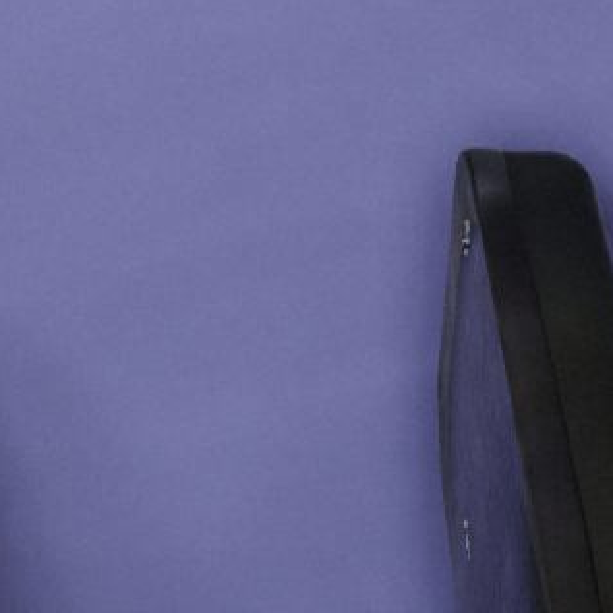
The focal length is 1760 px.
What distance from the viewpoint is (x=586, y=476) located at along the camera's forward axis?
2.80 inches

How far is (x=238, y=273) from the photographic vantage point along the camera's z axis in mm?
102

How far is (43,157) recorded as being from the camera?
103mm

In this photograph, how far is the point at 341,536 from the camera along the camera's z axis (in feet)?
0.327

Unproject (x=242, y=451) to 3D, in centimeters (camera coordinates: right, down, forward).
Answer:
(-0.4, 0.8, 10.0)

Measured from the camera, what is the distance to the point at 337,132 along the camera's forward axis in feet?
0.338

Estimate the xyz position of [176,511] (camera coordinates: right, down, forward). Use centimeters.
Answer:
(-0.7, 1.1, 10.0)

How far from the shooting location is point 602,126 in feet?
0.338

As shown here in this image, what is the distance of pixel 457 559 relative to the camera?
9.3 centimetres

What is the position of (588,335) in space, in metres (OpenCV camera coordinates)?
(0.012, 0.001, 0.077)

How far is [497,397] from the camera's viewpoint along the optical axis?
3.06 inches

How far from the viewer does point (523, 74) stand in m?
0.103
